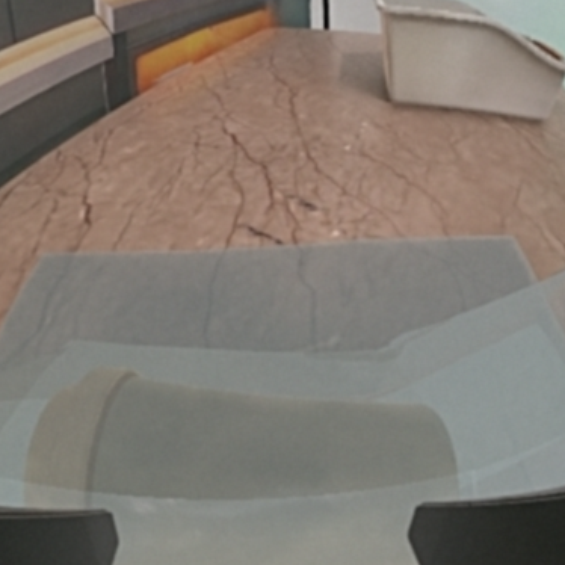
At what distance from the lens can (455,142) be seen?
0.428m

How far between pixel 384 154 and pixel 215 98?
10.79 inches

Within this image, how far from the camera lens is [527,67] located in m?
0.419

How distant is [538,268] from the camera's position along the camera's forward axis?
28.4cm

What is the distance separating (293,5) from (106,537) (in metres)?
1.351

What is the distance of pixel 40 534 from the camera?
4.9 cm

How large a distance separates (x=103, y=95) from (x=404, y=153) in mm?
419

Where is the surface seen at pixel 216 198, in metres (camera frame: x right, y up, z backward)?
(-0.058, 0.074, -0.362)

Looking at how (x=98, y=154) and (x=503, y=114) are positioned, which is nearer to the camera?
(x=98, y=154)

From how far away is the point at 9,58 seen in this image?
0.337 meters

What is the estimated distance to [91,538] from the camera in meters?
0.067

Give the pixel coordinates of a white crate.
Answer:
(432, 40)

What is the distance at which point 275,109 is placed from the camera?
0.505 meters

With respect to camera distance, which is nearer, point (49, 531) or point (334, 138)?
point (49, 531)

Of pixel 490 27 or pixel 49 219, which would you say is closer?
pixel 49 219

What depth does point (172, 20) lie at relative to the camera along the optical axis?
0.584m

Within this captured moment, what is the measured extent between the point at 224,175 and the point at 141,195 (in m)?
0.082

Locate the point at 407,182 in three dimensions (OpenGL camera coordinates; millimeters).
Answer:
(117, 91, -371)
